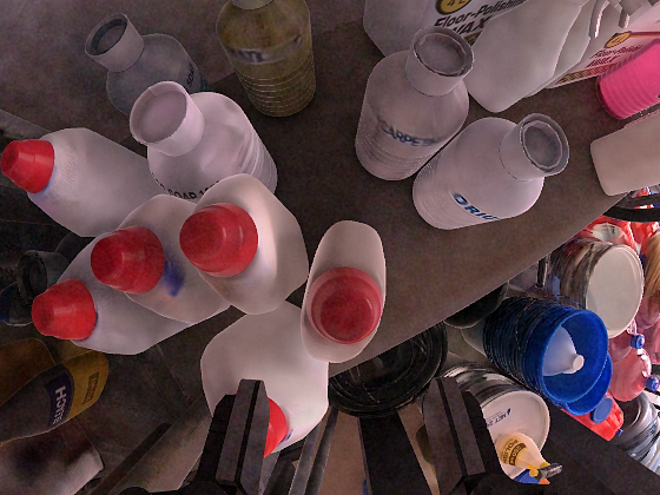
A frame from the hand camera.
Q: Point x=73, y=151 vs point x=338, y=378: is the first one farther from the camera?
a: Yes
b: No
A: b
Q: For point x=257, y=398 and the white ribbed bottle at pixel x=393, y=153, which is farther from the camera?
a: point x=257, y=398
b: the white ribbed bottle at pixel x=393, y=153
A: b
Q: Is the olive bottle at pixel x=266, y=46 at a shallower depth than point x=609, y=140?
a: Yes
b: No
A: a
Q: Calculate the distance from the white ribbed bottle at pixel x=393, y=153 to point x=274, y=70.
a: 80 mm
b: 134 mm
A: b
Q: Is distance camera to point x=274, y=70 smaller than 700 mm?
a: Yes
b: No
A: a
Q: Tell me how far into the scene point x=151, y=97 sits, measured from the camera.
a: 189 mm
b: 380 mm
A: a
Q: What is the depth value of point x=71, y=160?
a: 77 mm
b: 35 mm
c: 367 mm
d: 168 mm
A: d
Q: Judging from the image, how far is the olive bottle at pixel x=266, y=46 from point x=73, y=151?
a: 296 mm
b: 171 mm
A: b
